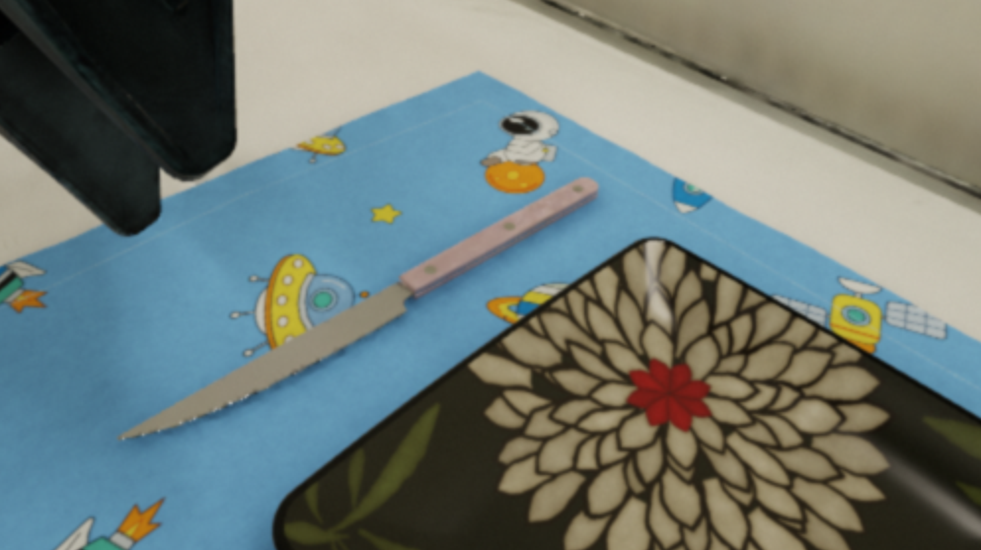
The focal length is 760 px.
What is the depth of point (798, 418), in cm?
27.1
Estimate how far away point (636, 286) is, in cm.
30.8
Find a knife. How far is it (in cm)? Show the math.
Location: (492, 245)
Opposite edges: (162, 431), (597, 183)
Apparent size = √((597 - 162)² + (431 - 183)²) = 501 px
Actual size ≈ 21.8 cm
Depth = focal length · actual size / apparent size = 760 · 21.8 / 501 = 33.1 cm
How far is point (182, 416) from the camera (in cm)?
27.0
